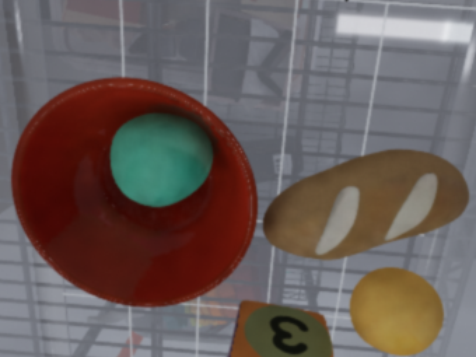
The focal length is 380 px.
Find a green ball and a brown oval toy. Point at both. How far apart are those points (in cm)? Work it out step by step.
Green ball: pixel (157, 165), depth ≈ 22.9 cm
Brown oval toy: pixel (374, 216), depth ≈ 24.5 cm
Difference across the image ≈ 13.8 cm
Depth difference = 24.5 − 22.9 = 1.6 cm
Straight-line distance = √(difference across the image² + depth difference²) = √(13.8² + 1.6²) = 13.9 cm
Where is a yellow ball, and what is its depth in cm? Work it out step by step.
Pixel: (375, 304)
Opposite edges: (377, 348), (415, 273)
Size in pixels = √((415 − 377)² + (348 − 273)²) = 84 px
Actual size ≈ 6.1 cm
Distance = focal length × actual size / size in pixels = 380 × 6.1 / 84 = 27.6 cm
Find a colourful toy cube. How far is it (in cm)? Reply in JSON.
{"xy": [272, 345], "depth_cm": 28.0}
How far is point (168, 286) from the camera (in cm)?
28.1
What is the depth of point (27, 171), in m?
0.250
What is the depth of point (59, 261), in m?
0.268
